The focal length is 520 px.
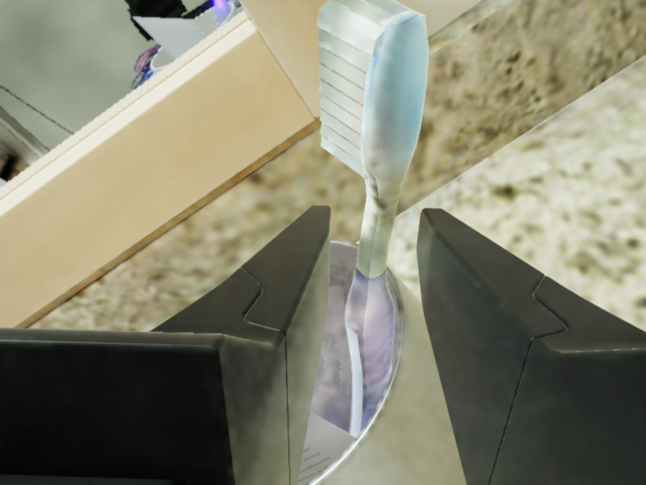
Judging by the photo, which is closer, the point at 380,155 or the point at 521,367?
the point at 521,367

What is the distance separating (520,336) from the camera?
0.205 ft

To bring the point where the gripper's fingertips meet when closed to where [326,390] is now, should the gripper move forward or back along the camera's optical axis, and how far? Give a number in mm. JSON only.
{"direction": "forward", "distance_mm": 103}

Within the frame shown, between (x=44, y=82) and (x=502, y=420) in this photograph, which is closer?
(x=502, y=420)

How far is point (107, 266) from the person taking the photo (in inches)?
11.26

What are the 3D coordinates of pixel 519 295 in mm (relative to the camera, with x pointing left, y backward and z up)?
(-26, -69, -7)

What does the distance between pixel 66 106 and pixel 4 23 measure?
40 millimetres

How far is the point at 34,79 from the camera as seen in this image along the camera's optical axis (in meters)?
0.237

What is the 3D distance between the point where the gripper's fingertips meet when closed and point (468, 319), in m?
0.037

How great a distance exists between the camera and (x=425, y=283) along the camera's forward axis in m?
0.101

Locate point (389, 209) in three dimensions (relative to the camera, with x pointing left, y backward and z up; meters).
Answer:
(-0.012, -0.098, 0.006)

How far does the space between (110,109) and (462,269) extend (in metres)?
0.223

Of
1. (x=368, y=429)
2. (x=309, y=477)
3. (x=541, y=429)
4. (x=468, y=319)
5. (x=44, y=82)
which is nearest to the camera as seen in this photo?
(x=541, y=429)

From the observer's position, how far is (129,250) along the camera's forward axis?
11.18 inches

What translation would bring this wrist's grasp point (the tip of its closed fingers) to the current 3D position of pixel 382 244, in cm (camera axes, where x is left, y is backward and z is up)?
(-0.1, 0.4, -0.3)

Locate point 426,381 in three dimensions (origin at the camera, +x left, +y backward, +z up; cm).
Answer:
(-2.4, -12.3, -3.3)

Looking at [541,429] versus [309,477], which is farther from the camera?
[309,477]

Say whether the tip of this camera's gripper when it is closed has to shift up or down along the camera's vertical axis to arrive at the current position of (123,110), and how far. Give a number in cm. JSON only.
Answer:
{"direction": "up", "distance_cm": 6.1}

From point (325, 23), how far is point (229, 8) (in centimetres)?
18.6

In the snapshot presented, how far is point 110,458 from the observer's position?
0.042 metres

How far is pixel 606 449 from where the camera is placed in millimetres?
47

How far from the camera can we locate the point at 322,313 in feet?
0.308

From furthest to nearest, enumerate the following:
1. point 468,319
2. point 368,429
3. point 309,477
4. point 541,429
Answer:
point 309,477 > point 368,429 > point 468,319 > point 541,429

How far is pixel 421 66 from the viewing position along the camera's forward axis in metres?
0.077

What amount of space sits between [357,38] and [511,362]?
4.8cm

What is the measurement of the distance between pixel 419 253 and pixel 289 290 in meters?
0.045
